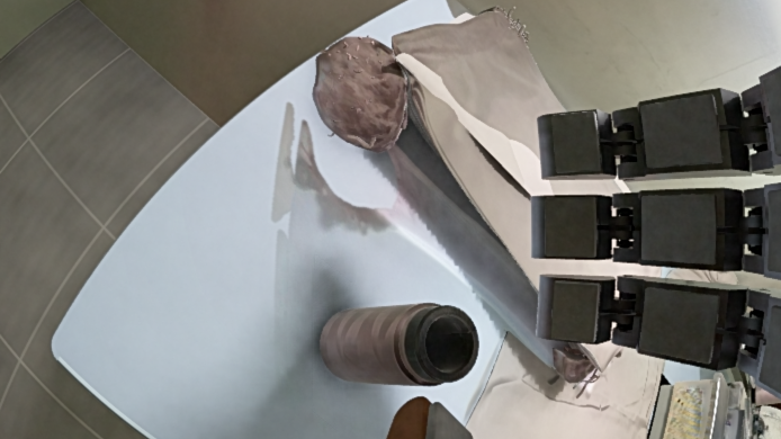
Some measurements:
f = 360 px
1. need width of the thin pink thread cone @ (361, 348)
Use cm.
3.4
2. What's the depth of the beige fabric panel @ (526, 172) in this frame in cm?
26.6
